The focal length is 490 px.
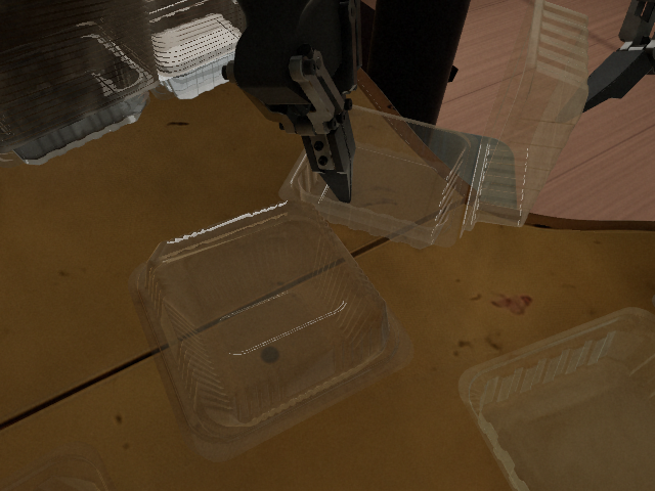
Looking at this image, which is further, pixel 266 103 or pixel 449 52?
pixel 449 52

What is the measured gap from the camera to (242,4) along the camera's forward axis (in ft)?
0.689

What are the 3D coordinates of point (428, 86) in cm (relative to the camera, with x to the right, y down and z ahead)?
(15.0, -23.7, 72.3)

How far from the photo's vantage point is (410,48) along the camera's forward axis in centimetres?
67.5

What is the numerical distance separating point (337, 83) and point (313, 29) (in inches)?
1.61

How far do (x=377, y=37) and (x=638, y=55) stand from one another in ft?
1.577

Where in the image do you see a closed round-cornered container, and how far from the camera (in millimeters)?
[289, 316], 195 millimeters

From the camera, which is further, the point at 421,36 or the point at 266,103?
the point at 421,36

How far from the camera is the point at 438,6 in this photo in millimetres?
629

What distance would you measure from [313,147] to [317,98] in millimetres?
52

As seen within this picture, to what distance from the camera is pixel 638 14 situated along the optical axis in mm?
293

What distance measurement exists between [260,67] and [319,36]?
42mm

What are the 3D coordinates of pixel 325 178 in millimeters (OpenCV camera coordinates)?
(-1, -40, 293)

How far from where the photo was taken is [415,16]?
0.642 m

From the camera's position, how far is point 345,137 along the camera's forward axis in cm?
27.3

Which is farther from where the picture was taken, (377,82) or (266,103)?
(377,82)

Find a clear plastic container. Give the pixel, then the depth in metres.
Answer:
(556, 36), 0.223 metres

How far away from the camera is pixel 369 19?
3.875 feet

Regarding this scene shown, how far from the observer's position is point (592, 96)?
27.6 centimetres
